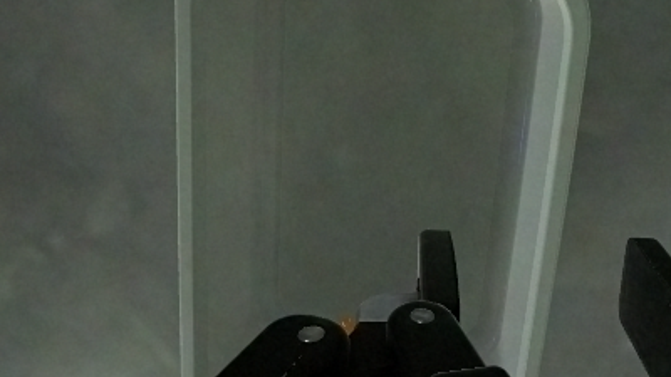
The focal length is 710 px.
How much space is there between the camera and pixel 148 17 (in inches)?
9.15

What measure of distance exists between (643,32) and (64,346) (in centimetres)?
23.2

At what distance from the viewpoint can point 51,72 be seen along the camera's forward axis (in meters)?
0.24

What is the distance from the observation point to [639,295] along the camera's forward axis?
0.489 feet

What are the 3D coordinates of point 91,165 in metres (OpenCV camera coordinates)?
(-0.081, -0.009, 0.255)

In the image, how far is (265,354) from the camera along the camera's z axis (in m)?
0.11

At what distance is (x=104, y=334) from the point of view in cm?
27.8

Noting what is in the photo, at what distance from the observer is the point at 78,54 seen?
24.1 centimetres

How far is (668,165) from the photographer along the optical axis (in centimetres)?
21.6

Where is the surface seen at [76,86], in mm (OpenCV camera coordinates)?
(-83, -34, 245)

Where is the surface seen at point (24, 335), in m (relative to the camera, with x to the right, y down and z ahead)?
(-0.112, 0.053, 0.285)

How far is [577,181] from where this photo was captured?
224mm

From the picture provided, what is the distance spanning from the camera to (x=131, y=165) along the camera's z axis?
25.2cm
